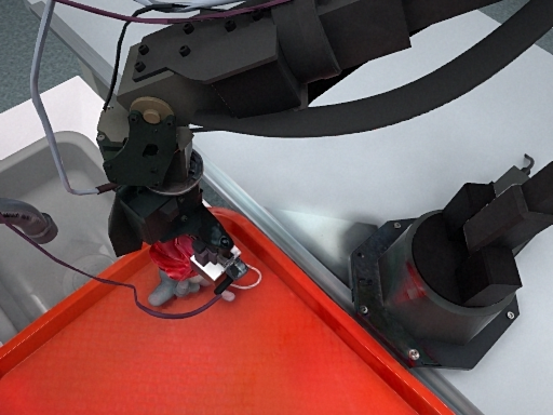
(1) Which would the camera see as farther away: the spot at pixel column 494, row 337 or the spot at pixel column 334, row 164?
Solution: the spot at pixel column 334, row 164
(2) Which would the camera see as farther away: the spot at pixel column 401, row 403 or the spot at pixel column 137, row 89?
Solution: the spot at pixel column 401, row 403
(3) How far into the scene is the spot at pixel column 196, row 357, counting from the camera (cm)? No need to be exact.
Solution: 39 cm
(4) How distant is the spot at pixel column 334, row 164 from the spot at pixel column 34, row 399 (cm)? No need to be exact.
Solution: 37 cm
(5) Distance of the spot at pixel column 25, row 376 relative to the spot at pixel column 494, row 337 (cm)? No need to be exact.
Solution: 42 cm
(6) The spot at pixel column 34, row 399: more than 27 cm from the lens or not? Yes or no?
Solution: yes
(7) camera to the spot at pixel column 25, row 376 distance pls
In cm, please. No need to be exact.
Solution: 37 cm
